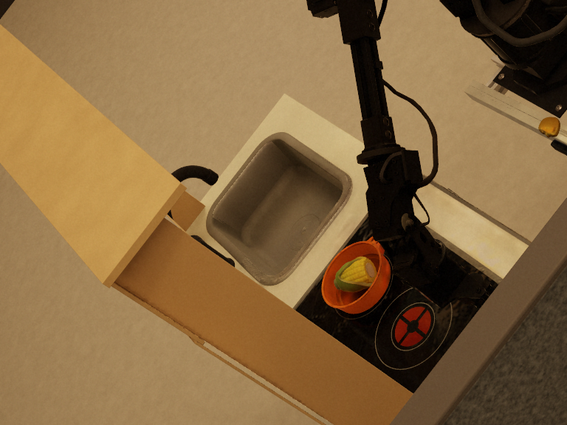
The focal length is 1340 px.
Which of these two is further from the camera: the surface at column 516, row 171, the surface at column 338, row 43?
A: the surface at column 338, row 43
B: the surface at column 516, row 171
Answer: A
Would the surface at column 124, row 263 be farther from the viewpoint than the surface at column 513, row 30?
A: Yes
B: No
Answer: B
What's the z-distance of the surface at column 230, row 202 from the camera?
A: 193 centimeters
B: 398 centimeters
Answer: A
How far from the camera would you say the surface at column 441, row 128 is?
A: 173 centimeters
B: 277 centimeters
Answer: B
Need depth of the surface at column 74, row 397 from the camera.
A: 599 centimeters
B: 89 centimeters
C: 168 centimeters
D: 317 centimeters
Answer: D
